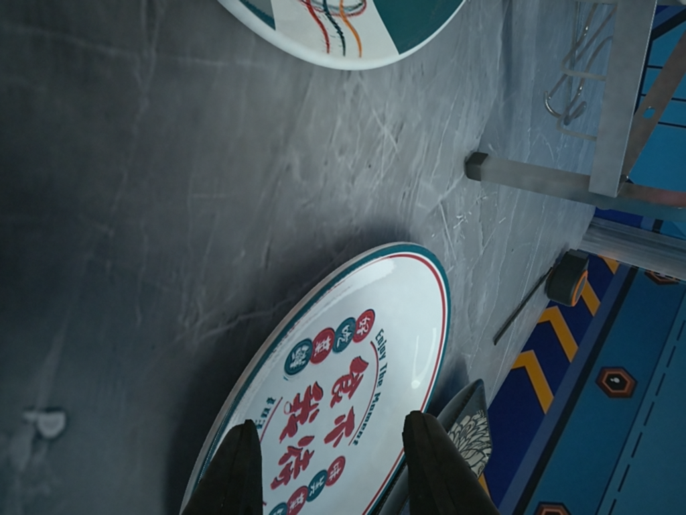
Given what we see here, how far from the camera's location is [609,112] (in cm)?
22.5

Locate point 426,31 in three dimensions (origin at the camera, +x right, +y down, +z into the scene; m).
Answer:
(0.030, -0.082, 0.184)

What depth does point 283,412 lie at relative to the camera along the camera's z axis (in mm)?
228

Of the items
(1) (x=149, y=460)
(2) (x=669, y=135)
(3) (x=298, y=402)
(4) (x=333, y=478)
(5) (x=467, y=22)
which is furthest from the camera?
(2) (x=669, y=135)

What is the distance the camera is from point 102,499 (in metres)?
0.171

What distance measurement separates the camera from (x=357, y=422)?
295 mm

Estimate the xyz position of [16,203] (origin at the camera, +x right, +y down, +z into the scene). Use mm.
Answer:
(-77, -13, 120)

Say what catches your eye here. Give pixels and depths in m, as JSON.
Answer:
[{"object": "silver dish rack", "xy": [618, 112], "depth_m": 0.222}]

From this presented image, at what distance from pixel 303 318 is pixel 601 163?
16.6cm

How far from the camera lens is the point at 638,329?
2.243 feet

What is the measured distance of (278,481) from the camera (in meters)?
0.246

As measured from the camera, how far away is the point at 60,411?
0.147 metres

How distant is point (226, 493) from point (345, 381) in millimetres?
193

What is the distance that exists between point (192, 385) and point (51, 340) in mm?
60

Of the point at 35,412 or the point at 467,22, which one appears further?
the point at 467,22

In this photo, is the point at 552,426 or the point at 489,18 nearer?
the point at 489,18

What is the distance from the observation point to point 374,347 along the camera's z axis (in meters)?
0.279

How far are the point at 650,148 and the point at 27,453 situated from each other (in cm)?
73.0
